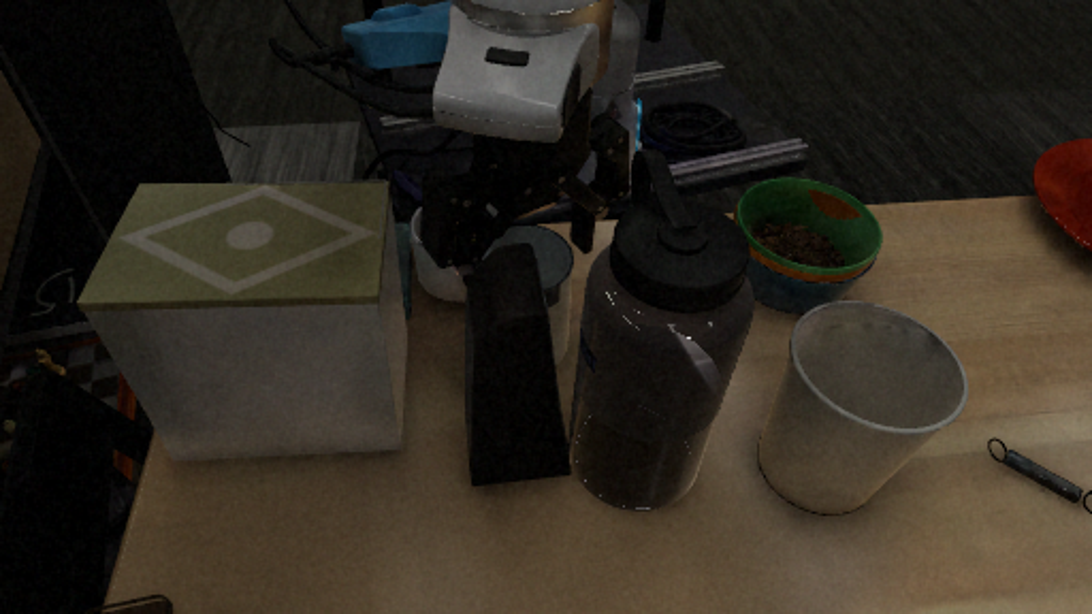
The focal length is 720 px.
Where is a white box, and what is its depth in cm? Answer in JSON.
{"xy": [231, 365], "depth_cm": 43.2}
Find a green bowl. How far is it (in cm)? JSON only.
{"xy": [768, 199], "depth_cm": 65.1}
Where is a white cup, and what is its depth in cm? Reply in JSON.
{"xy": [858, 359], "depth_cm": 49.1}
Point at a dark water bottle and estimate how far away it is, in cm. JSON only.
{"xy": [657, 384], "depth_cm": 37.9}
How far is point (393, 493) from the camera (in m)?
0.488
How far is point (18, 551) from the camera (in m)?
0.676
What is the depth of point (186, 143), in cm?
160.9
